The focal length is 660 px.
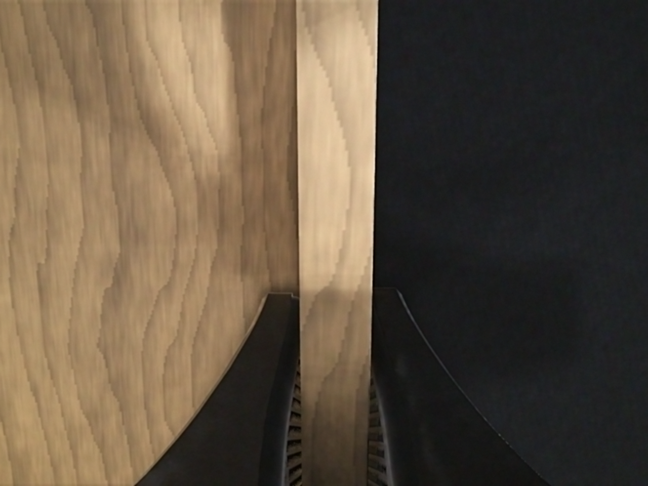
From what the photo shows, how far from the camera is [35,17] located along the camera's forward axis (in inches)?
3.85

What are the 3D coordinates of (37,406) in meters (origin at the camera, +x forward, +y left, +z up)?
(0.116, 0.050, -0.029)

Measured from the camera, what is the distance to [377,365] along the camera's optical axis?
79 mm

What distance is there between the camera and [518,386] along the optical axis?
4.82 inches

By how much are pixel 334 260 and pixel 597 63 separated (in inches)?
2.50

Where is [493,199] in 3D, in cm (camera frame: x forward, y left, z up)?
(11.3, -2.9, 0.7)

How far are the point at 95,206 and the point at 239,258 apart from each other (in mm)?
24

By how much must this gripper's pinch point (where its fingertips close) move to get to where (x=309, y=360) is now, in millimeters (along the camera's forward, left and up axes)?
(-30, 3, 2)

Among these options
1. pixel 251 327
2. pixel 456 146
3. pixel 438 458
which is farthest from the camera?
pixel 456 146

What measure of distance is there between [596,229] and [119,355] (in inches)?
3.35

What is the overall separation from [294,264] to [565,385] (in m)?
0.057

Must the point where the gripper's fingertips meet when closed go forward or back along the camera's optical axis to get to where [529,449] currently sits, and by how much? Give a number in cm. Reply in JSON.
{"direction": "forward", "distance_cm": 2.1}

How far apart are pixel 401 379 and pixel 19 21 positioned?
7.6cm

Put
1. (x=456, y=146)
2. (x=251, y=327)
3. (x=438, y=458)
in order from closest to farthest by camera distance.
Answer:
1. (x=438, y=458)
2. (x=251, y=327)
3. (x=456, y=146)

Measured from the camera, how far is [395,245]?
4.51 inches

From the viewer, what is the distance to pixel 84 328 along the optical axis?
0.366 feet

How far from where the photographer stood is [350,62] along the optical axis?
0.216ft

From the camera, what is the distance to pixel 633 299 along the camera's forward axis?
118 mm

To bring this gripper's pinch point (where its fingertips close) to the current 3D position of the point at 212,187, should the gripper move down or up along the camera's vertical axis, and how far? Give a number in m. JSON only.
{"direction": "up", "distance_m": 0.024}

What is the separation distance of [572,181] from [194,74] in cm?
6.5

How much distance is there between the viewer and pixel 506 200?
0.113m

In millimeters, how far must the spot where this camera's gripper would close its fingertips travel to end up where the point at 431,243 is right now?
25

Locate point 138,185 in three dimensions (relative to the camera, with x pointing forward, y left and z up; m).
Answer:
(0.105, 0.029, 0.009)

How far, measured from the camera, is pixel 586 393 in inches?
4.84

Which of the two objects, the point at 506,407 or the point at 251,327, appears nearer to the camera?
the point at 251,327

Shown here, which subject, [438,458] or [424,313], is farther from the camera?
[424,313]

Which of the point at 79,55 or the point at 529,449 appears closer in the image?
the point at 79,55
